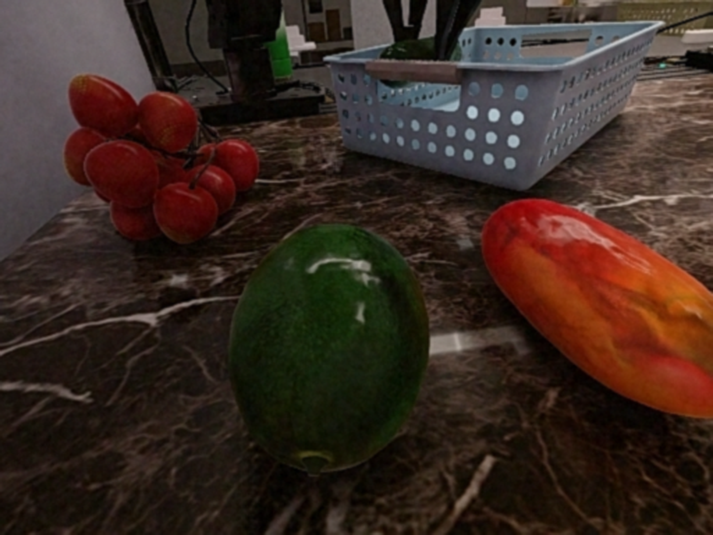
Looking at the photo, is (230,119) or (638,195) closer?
(638,195)

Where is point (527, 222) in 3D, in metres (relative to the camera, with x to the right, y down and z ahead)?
(0.072, -0.019, 0.148)

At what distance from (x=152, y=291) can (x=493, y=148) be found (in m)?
0.242

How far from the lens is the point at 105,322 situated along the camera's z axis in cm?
18.1

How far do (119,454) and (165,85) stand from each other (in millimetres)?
769

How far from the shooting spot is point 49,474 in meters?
0.121

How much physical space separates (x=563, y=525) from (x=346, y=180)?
26.3cm

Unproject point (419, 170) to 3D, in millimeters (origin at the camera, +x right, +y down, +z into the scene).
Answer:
(56, -86, 312)

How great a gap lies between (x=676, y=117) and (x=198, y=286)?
501 millimetres

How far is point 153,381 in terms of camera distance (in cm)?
14.9

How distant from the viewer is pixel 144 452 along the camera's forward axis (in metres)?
0.125

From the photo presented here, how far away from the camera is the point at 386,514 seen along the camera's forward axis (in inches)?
4.10

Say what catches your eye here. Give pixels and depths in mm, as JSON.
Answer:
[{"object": "red orange mango", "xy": [580, 296], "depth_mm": 120}, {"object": "dark green produce", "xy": [300, 347], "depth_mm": 84}, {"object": "blue plastic basket", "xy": [542, 127], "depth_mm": 228}]

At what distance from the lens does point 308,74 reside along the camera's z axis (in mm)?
800

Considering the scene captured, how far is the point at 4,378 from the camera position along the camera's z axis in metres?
0.156

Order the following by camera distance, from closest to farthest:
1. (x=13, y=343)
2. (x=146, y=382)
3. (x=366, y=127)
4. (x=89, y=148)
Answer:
(x=146, y=382) < (x=13, y=343) < (x=89, y=148) < (x=366, y=127)

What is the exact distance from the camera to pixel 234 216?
26.6 cm

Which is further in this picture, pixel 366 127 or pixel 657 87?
pixel 657 87
